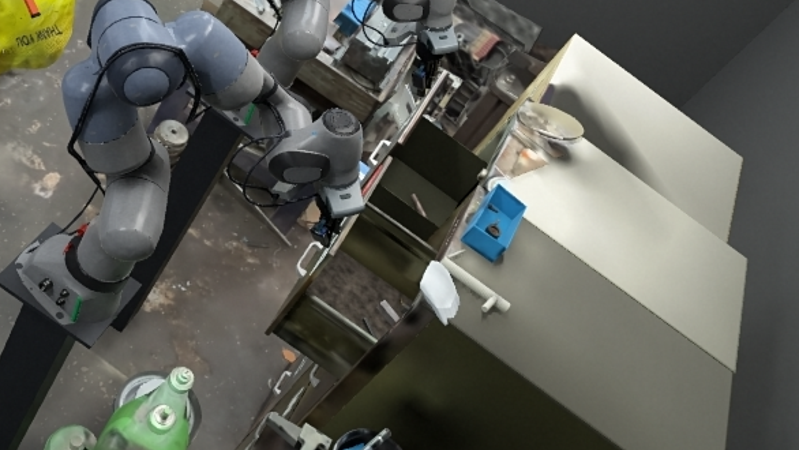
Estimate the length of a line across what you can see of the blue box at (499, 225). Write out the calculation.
Actual size ≈ 9.2 cm
Edges: (476, 212), (513, 233)
Size in the image = √((513 − 476)² + (233 − 212)²) = 43 px
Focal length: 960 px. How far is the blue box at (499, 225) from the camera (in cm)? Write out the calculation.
Distance = focal length × actual size / size in the image = 960 × 9.2 / 43 = 205.4 cm
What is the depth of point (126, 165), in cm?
158.5
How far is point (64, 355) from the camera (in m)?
2.14
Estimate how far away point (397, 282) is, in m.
2.38
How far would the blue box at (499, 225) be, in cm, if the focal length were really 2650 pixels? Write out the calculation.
Distance = focal length × actual size / size in the image = 2650 × 9.2 / 43 = 567.0 cm
